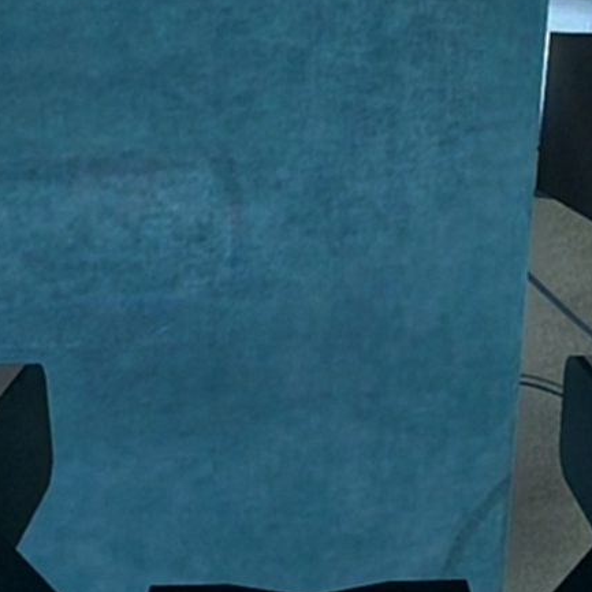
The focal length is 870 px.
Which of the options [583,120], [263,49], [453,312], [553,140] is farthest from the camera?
[553,140]

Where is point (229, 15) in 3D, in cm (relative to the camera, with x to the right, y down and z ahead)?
(-3.1, -13.2, 40.5)

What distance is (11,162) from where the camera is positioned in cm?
42.1

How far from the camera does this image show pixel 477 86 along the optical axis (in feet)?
1.383

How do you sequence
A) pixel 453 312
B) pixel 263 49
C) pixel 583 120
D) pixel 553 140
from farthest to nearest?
pixel 553 140 → pixel 583 120 → pixel 453 312 → pixel 263 49

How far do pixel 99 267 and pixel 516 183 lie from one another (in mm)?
214

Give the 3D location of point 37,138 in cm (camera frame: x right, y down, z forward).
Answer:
(-12.3, -7.5, 41.8)

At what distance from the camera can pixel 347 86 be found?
418mm

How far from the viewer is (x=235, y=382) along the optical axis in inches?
18.19

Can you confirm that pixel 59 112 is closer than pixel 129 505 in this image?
Yes

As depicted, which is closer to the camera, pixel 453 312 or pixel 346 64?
pixel 346 64

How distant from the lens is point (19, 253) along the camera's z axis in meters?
0.435

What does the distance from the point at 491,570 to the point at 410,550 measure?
0.163ft

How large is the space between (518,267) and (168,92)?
0.650 ft

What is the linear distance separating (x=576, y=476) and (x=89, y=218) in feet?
1.093

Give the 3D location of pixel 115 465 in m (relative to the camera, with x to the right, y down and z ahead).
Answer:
(-0.096, 0.090, 0.473)

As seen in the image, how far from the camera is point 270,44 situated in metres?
0.410

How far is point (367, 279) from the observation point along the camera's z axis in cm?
44.9

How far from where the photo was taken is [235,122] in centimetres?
42.1

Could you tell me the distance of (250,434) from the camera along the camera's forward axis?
0.471 meters

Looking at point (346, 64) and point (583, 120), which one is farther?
point (583, 120)

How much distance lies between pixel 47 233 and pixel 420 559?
272mm

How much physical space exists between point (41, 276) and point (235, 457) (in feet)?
0.457
